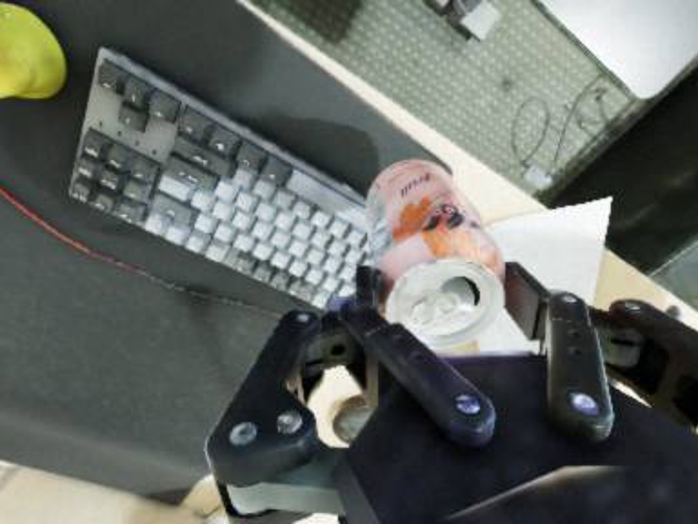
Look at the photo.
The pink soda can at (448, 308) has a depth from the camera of 15.3 centimeters.
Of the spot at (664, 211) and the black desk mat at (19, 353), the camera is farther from the spot at (664, 211).
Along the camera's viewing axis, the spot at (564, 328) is 9.5 centimeters out.
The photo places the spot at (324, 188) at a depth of 30.3 centimeters.
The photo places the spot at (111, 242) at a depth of 36.9 centimeters.
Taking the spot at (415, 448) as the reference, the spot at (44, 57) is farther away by 18.2 centimeters.
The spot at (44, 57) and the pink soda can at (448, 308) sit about 33.2 centimeters from each other.
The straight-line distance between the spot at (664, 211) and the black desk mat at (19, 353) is 128.0 centimeters.
